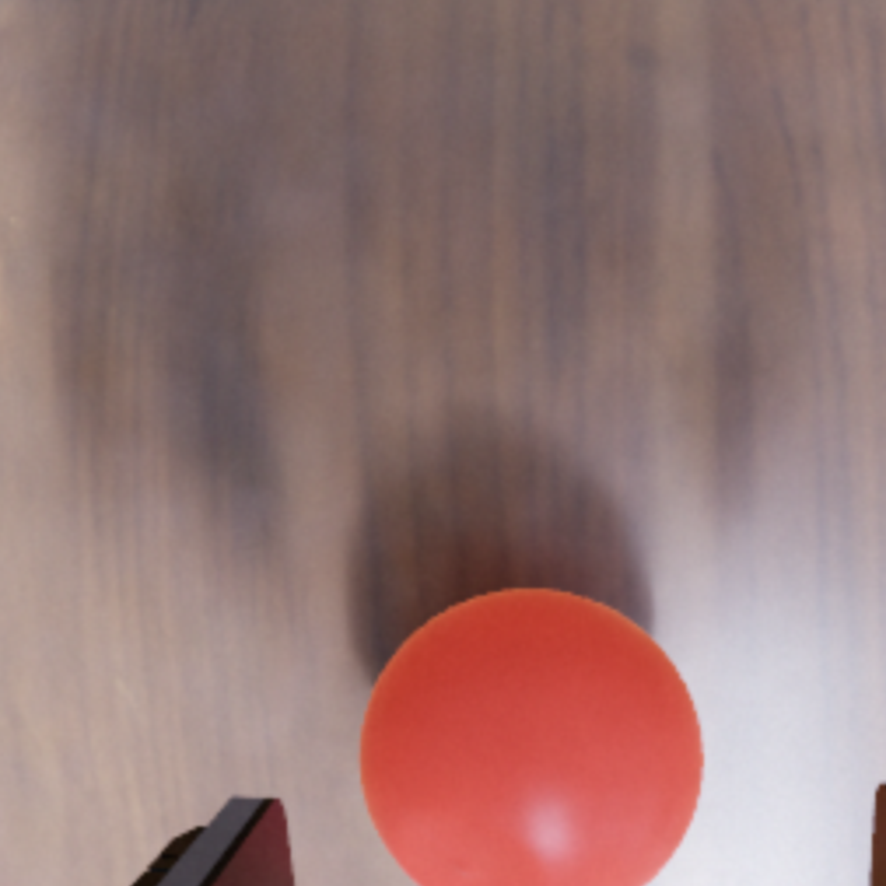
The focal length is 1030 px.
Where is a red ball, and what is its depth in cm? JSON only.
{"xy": [481, 740], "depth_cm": 15.3}
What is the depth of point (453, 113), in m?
0.207
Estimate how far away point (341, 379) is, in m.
0.208
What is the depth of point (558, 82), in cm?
20.7
